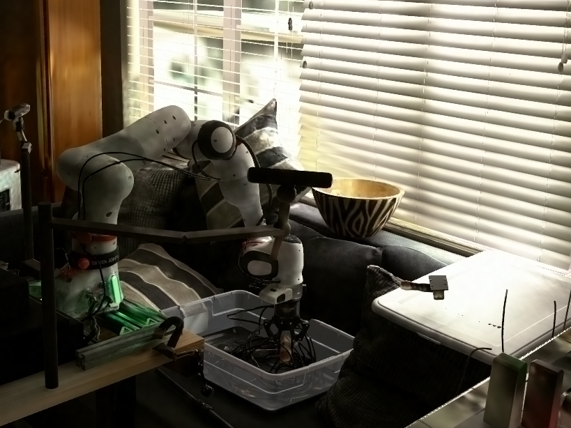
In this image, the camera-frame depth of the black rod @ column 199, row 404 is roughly 2.25 m.
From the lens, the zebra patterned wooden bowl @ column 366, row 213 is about 2.64 m away.
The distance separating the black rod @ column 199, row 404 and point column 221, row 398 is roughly 0.12 m.
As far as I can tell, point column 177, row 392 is 2.34 m from the camera.
